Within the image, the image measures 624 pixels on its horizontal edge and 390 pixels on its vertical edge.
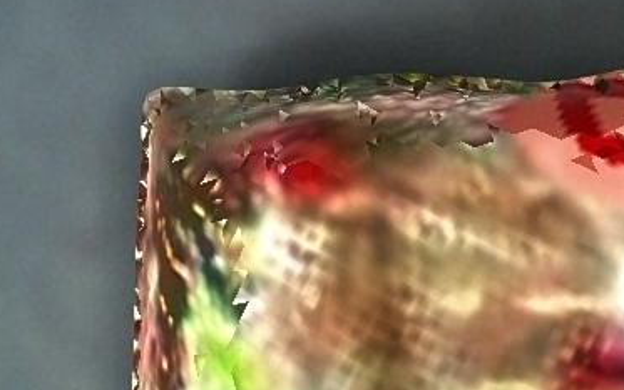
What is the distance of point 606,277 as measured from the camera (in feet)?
0.380

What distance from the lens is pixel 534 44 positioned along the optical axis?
0.503ft

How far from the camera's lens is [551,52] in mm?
153

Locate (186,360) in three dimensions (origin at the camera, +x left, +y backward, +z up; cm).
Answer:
(1.2, -13.1, -1.5)

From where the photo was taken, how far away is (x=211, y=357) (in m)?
0.128

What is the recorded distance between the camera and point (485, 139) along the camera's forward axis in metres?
0.127

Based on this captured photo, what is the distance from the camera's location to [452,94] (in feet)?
0.446

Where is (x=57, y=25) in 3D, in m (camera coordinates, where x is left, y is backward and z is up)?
(0.027, -0.157, 0.018)

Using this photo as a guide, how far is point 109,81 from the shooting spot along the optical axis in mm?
157

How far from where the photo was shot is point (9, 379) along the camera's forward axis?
16.0 centimetres

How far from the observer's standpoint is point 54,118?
158 mm

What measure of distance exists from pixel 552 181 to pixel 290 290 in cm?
2.5

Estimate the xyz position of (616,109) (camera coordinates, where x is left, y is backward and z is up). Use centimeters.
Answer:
(-2.8, -12.8, 0.8)

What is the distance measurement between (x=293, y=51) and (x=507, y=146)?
0.121 feet
